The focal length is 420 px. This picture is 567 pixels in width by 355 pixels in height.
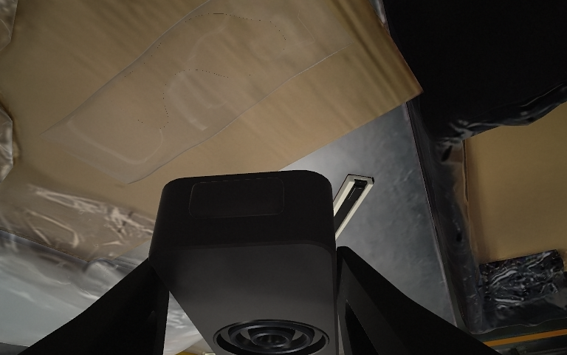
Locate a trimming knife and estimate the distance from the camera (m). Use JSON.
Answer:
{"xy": [345, 203], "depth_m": 0.329}

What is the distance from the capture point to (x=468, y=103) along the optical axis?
0.384 metres

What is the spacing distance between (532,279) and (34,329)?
0.676 meters

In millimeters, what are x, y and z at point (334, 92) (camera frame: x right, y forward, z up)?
(30, 251, 50)

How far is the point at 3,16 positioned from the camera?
20.5cm

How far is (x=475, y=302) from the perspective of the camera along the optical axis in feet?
2.048

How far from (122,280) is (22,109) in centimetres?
20.5

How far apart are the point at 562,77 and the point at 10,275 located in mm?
488

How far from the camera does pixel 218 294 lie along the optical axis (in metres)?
0.113

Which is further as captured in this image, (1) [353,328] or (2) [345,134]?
(2) [345,134]

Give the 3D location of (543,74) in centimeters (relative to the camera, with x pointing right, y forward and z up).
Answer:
(22.3, 36.6, 8.9)

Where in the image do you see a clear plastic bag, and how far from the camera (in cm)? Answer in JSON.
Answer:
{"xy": [220, 58], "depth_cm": 20.1}

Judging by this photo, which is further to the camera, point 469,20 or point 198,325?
point 469,20

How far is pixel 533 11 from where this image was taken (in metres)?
0.419

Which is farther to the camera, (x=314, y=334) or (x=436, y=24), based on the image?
(x=436, y=24)

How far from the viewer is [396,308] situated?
0.078 meters

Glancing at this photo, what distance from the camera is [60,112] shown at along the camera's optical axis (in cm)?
25.3

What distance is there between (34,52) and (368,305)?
22.1cm

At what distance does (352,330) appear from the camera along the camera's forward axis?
0.339 feet
